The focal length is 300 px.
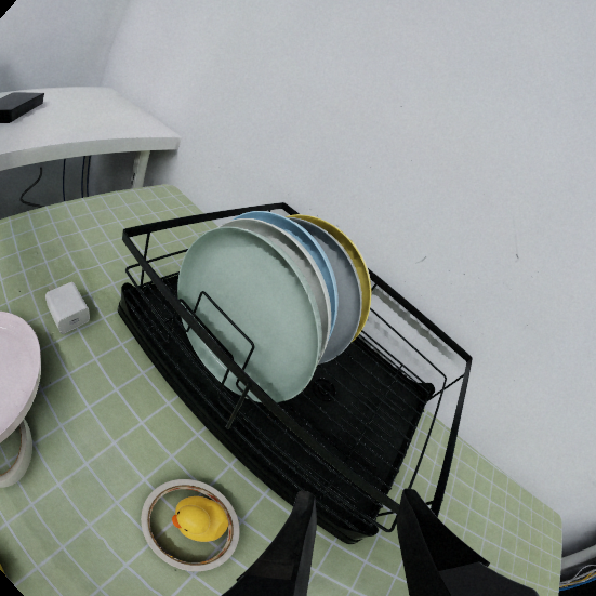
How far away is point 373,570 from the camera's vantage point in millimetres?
227

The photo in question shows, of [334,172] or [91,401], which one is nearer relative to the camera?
[91,401]

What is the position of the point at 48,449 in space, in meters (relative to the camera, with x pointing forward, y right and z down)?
(0.194, -0.251, 0.146)

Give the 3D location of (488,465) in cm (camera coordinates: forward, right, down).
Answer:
(40.0, 33.6, 31.1)

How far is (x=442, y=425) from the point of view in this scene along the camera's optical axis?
17.27 inches

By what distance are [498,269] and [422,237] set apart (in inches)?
4.96

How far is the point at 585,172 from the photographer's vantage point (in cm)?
23.6

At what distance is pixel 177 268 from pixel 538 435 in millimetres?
715

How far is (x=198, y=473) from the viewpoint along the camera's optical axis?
0.840 ft

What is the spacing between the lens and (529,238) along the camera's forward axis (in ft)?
1.05

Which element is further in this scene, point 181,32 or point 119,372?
point 181,32

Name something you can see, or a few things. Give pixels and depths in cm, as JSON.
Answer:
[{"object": "white block", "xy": [74, 305], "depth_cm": 28.8}, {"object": "white tape roll", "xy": [217, 499], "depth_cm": 23.0}, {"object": "black dish rack", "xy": [221, 351], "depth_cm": 22.7}, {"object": "yellow rubber duck", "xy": [196, 525], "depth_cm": 18.7}, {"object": "pink plate", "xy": [9, 346], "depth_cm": 22.5}]

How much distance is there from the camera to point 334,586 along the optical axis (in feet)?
0.67

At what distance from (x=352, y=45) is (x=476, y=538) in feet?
2.60

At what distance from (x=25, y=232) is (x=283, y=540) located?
55.7cm

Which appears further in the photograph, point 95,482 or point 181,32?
point 181,32

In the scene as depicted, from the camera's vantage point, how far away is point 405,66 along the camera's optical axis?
32.5 cm

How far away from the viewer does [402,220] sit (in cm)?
42.0
